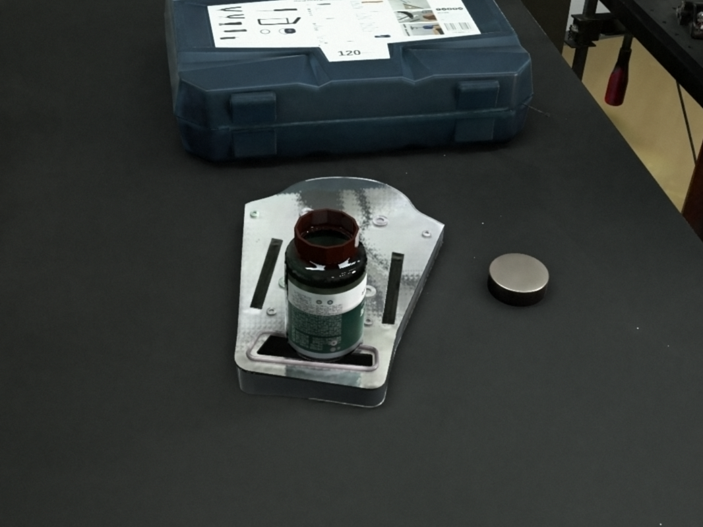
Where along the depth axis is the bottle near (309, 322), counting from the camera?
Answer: 787 millimeters.
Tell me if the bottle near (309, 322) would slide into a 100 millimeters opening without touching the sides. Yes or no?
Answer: Yes.
